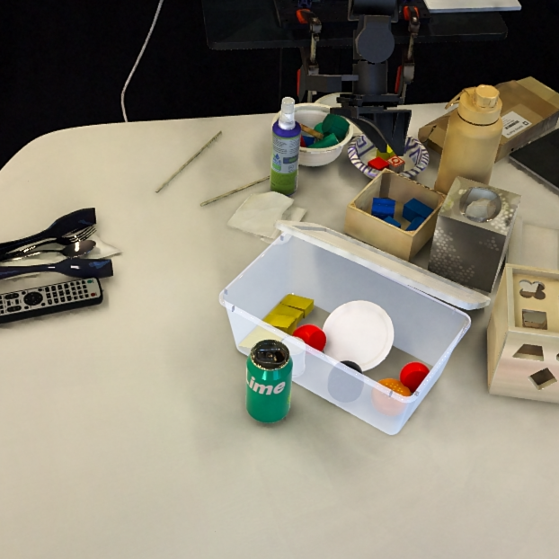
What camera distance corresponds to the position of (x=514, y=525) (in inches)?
48.03

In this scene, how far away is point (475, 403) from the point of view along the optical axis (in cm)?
136.3

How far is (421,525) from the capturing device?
3.988ft

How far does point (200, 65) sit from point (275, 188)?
1.815 m

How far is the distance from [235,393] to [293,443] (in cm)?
12.1

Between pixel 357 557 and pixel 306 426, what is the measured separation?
8.40 inches

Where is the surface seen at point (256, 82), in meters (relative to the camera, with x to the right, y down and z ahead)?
(-0.081, -0.700, 3.295)

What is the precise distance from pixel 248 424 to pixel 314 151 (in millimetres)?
582

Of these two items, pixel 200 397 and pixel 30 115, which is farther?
pixel 30 115

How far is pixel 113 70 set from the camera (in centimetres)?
331.1

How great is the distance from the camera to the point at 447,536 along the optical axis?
1205 mm

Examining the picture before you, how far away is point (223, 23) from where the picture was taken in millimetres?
1829

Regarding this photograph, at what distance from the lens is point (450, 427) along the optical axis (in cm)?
133.0

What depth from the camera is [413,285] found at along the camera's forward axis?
4.412ft

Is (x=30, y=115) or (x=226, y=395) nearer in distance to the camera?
(x=226, y=395)

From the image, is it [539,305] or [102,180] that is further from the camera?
[102,180]

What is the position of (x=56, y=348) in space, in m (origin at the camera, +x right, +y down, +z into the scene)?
(-0.339, 0.104, 1.410)
